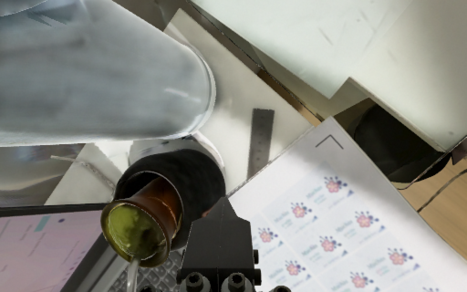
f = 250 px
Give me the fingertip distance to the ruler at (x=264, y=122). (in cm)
It's 16.5 cm.
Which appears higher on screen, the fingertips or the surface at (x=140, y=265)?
The fingertips are higher in the photo.
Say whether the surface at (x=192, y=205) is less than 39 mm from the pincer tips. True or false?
false
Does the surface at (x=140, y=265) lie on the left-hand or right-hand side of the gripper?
My answer: left.
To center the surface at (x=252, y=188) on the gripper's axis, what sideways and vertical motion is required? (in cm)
The gripper should go 2.8 cm right and 6.7 cm down.
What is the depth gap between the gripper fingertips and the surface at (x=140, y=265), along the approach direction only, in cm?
Estimated 6.5 cm.
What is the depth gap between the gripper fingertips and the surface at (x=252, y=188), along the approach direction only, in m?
Still 0.140 m.
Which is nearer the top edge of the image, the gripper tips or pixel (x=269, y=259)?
The gripper tips are nearer the top of the image than pixel (x=269, y=259).
